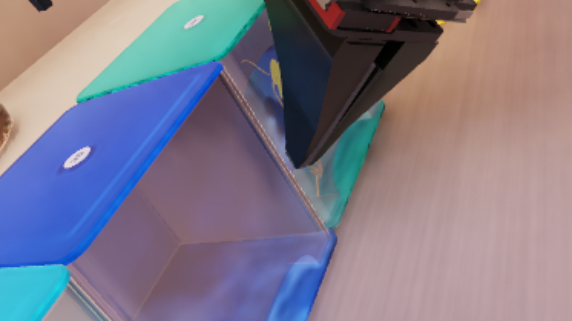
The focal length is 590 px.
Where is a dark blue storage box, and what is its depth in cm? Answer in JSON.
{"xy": [216, 289], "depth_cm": 23.5}
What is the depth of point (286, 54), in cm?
25.9
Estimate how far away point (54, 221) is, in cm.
21.5
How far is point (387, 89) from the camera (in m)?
0.253
